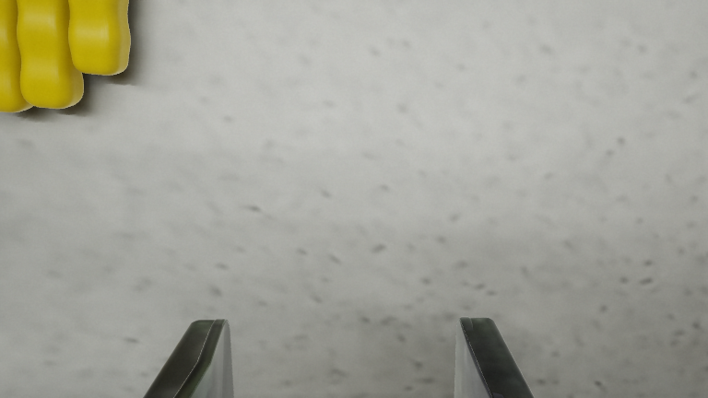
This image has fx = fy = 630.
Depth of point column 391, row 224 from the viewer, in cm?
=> I'd estimate 16.4 cm.
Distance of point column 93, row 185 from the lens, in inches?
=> Around 6.4 in.
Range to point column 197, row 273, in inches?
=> 6.7 in.
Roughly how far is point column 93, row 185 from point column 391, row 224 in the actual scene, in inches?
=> Estimated: 3.1 in.
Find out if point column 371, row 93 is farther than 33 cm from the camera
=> No
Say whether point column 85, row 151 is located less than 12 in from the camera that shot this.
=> Yes
